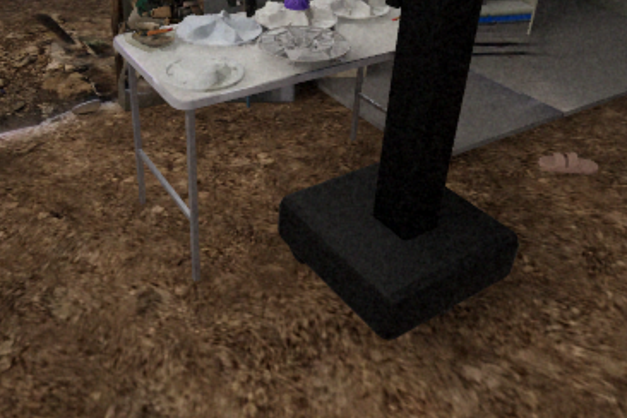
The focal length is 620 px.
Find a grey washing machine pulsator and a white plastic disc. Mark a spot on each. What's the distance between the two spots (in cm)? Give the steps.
Grey washing machine pulsator: at (324, 40), depth ~ 205.3 cm
White plastic disc: at (191, 67), depth ~ 187.9 cm
Offset across the image ~ 43.1 cm
Depth offset = 205.3 - 187.9 = 17.4 cm
Total distance = sqrt(offset across the image**2 + depth offset**2) = sqrt(43.1**2 + 17.4**2) = 46.5 cm
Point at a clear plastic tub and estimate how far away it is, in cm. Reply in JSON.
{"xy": [129, 35], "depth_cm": 207.8}
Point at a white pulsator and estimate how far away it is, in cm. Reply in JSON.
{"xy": [341, 5], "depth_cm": 244.7}
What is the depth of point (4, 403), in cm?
168.5
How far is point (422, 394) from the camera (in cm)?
175.8
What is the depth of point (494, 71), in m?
3.69
